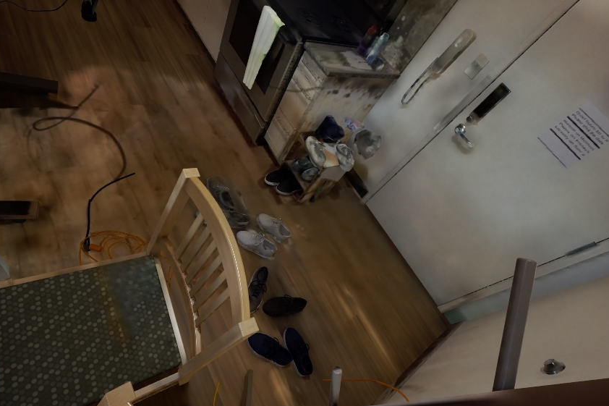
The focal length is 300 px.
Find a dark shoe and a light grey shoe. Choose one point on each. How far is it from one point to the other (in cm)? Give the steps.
Dark shoe: at (275, 307), depth ≈ 160.6 cm
Light grey shoe: at (270, 229), depth ≈ 186.2 cm
Gap in the image plane ≈ 39.9 cm
Depth gap = 186.2 - 160.6 = 25.6 cm
Straight-line distance = √(gap in the image plane² + depth gap²) = √(39.9² + 25.6²) = 47.4 cm
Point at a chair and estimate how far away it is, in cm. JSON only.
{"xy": [92, 345], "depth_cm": 89.3}
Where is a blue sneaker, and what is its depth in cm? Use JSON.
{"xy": [297, 341], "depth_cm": 154.2}
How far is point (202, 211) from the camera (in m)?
0.834
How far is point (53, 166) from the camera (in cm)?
157.6
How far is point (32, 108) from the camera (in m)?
1.704
